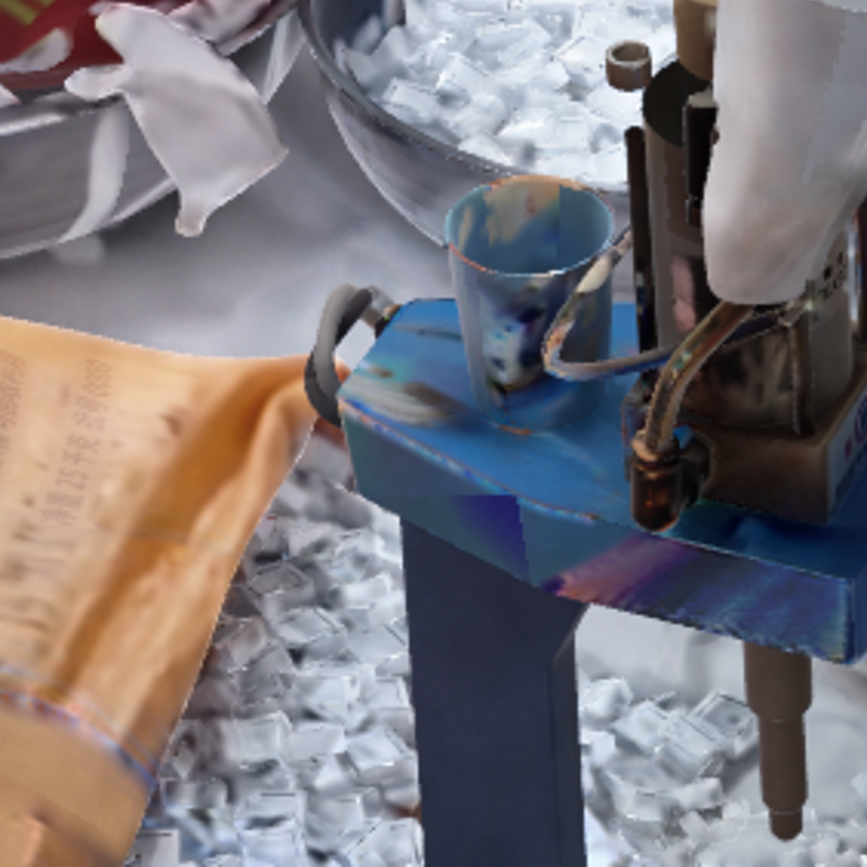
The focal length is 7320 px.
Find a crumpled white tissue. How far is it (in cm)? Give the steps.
Location: (182, 130)
Edge pixels: (101, 13), (240, 190)
Span in pixels = sqrt((240 - 101)**2 + (190 - 13)**2) = 225 px
Physical span ~ 8.2 cm
Depth = focal length * physical span / span in pixels = 7320 * 8.2 / 225 = 266.8 cm
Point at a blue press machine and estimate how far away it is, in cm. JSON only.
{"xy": [490, 779], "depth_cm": 223.0}
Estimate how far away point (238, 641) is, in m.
2.442
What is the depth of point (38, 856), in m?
2.327
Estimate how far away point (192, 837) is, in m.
2.382
